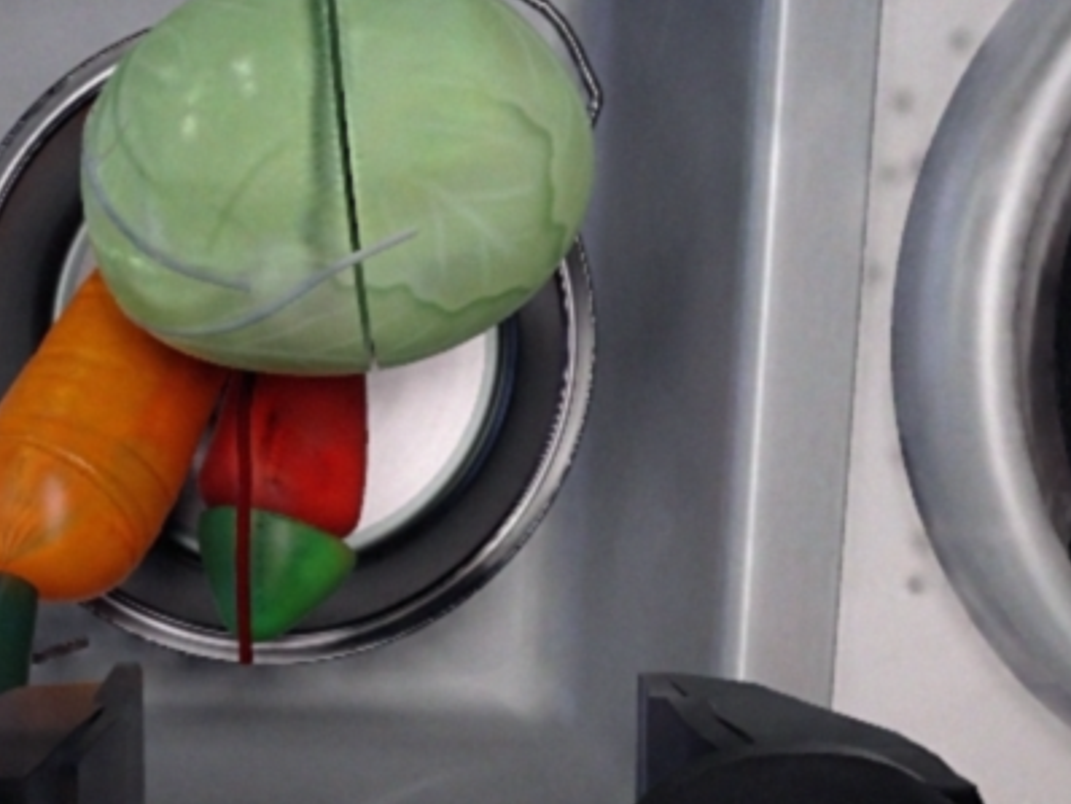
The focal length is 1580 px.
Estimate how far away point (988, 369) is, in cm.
20.1
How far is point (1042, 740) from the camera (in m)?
0.220
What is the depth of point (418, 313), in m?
0.210
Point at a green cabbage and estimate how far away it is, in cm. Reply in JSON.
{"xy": [343, 122], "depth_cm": 21.1}
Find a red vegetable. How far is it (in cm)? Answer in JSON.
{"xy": [300, 442], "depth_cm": 23.9}
